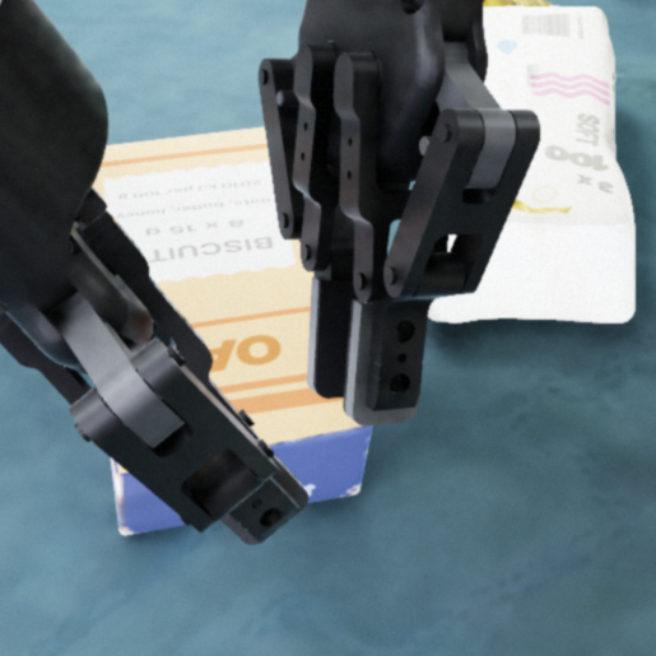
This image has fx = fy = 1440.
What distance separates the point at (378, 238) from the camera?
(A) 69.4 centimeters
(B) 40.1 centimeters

(B)

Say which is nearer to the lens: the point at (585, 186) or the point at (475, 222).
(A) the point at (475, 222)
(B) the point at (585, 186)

(A)

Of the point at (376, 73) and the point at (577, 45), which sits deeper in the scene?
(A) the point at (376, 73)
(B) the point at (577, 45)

(B)

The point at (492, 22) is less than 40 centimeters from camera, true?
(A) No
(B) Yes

(A)

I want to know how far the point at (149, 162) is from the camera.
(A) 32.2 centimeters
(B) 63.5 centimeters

(B)

